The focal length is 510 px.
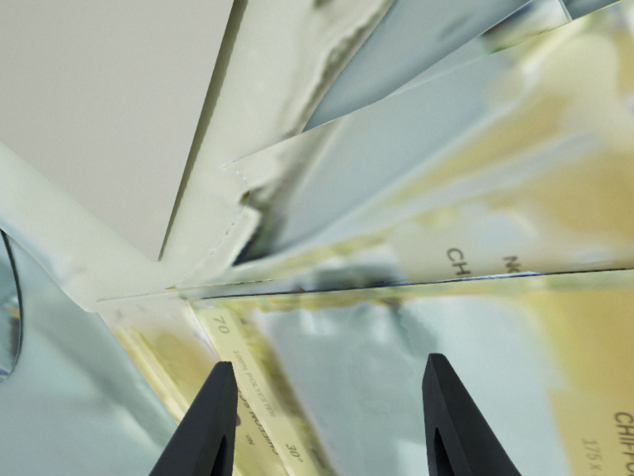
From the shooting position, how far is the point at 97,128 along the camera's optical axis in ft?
0.989

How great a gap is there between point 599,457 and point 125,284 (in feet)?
1.090

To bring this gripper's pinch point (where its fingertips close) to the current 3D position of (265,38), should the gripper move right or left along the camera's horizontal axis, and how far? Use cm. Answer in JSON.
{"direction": "left", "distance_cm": 2.6}

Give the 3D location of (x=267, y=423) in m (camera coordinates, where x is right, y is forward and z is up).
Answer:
(-0.038, 0.384, -0.140)

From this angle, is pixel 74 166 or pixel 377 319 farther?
pixel 74 166

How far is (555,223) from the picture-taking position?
0.206 metres

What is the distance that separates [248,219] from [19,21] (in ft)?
0.546

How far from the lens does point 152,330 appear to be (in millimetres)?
409

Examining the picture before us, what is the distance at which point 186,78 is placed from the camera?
24.8 centimetres

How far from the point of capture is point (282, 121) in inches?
10.16

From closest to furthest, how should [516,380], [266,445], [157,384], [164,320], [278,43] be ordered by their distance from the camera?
[278,43] → [516,380] → [164,320] → [266,445] → [157,384]

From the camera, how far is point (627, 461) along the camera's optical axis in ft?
0.795

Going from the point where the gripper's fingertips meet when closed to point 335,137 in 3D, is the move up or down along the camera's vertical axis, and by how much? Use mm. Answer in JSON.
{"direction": "up", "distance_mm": 78}

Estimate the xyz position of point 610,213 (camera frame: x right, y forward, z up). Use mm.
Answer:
(114, 194, 9)

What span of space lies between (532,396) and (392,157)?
0.451ft

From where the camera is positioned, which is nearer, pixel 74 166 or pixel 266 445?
pixel 74 166

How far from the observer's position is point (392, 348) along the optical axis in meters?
0.277

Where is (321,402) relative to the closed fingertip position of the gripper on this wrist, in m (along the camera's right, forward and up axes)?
(0.000, 0.218, -0.078)

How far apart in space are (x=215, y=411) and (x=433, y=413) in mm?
45

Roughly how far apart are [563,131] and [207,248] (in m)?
0.215

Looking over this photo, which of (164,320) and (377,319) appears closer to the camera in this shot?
(377,319)

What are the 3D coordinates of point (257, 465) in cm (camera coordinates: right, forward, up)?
(-5.3, 45.1, -20.2)

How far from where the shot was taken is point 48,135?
0.329 metres

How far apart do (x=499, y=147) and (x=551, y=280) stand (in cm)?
6.1

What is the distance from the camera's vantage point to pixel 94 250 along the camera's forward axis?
15.49 inches

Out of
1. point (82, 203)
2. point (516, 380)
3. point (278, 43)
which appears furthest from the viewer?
point (82, 203)

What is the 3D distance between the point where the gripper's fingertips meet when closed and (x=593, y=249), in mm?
142
